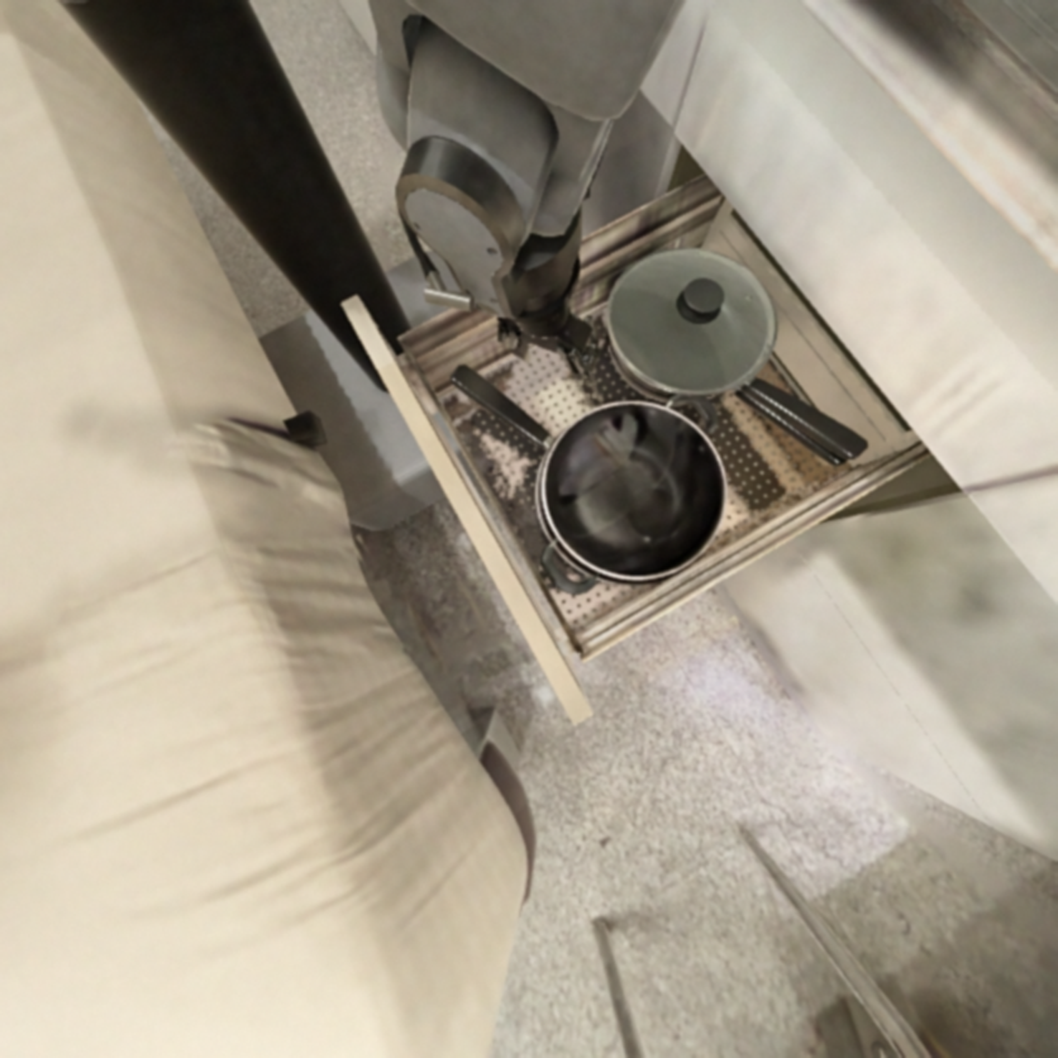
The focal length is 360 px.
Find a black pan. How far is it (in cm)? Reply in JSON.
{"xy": [605, 481], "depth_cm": 51.2}
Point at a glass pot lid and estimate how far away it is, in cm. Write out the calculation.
Location: (681, 298)
Edges: (607, 322), (776, 322)
Span in the image = 776 - 607 = 169 px
Real span: about 22.0 cm
Distance = focal length * real span / span in the image = 360 * 22.0 / 169 = 46.9 cm
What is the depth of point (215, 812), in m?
0.318
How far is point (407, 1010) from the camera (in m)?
0.297
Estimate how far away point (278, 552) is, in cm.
40.1
